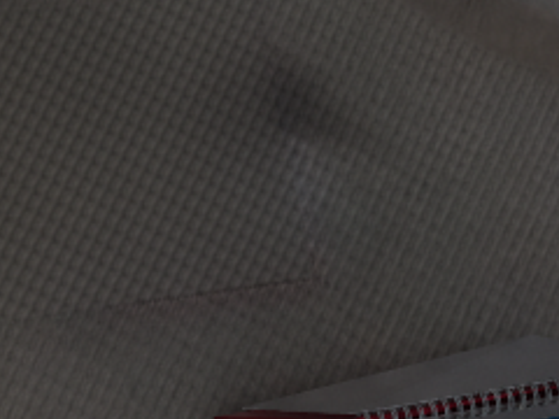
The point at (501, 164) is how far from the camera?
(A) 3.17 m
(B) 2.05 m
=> (B) 2.05 m
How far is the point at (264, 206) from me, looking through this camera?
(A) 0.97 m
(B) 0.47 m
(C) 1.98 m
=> (C) 1.98 m
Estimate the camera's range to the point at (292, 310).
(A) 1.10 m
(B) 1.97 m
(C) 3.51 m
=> (B) 1.97 m
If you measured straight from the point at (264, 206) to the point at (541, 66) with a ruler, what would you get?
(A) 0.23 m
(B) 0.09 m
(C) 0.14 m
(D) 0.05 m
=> (A) 0.23 m
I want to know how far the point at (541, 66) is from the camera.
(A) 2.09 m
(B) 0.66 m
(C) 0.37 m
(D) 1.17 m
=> (A) 2.09 m
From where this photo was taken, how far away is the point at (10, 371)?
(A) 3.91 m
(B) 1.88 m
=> (B) 1.88 m
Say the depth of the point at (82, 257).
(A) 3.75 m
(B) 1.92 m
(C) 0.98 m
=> (B) 1.92 m
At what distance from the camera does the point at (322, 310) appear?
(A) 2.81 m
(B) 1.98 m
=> (B) 1.98 m
